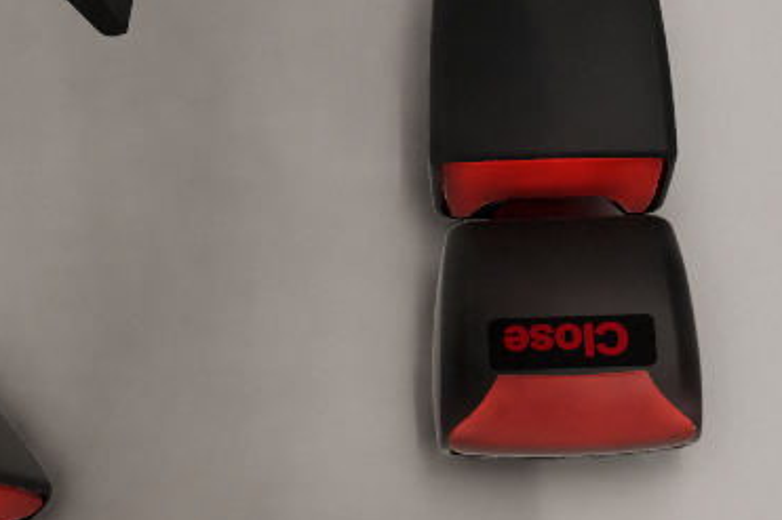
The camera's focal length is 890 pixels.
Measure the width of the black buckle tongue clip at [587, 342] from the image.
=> It's about 48 mm across.
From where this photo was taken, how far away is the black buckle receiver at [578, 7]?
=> About 182 mm from the camera.
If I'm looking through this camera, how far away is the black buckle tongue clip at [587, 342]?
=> 160 mm or so.
